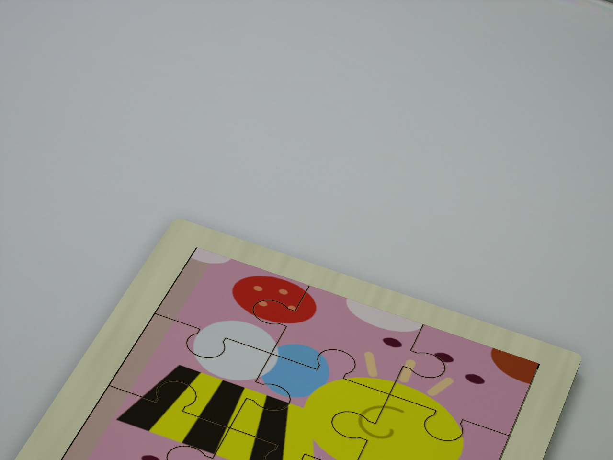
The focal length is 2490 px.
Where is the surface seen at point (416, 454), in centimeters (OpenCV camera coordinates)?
(2.5, 5.2, 57.4)

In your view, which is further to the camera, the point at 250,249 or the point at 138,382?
the point at 250,249

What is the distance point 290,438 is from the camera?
57.0 centimetres

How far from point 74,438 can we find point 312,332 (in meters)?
0.072

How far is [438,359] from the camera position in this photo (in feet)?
1.976

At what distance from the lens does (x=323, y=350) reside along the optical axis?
0.597m

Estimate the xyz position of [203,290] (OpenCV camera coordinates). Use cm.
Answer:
(-2.5, 1.5, 60.7)

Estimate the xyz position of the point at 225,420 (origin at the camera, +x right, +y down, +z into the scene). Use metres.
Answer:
(-0.019, 0.044, 0.571)

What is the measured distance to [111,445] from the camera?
558mm

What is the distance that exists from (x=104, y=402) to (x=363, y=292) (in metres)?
0.082

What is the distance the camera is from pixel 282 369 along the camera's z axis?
58.9 cm

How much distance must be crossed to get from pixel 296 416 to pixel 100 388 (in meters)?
0.046

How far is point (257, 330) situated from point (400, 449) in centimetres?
4.9

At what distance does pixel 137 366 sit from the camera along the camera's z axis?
58.1cm

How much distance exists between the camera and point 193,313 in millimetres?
600

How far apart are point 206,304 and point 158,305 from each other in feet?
0.039

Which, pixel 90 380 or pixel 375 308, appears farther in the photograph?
pixel 375 308

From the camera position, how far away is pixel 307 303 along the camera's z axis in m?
0.610

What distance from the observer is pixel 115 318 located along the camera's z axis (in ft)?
1.947

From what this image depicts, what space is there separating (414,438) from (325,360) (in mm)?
31
